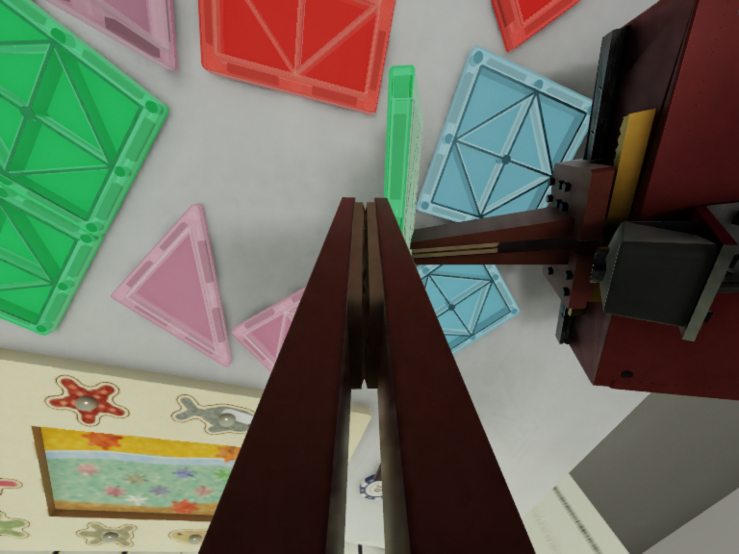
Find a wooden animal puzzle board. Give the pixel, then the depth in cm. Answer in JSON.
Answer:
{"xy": [101, 481], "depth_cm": 19.6}

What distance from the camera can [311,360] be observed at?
2.4 cm

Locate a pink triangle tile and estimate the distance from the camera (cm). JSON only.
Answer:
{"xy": [174, 297], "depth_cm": 13.9}

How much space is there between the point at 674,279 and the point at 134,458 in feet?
1.06

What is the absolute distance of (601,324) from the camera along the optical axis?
10.8 cm

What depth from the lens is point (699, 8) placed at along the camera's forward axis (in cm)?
6.0

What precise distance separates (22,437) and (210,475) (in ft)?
0.41

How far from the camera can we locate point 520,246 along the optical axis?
0.366ft

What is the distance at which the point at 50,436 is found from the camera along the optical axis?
0.17 meters

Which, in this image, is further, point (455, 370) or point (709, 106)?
point (709, 106)

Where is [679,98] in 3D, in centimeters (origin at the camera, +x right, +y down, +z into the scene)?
(8.6, -5.0, 6.8)

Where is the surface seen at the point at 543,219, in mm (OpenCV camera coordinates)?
(73, -24, 103)

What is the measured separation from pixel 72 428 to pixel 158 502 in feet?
0.36

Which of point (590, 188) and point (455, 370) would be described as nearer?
point (455, 370)

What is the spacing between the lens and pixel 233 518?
0.049 ft

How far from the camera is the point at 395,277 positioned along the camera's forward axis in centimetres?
3.5

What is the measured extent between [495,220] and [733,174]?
6.5cm

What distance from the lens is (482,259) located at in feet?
0.37

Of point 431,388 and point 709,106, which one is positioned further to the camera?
point 709,106
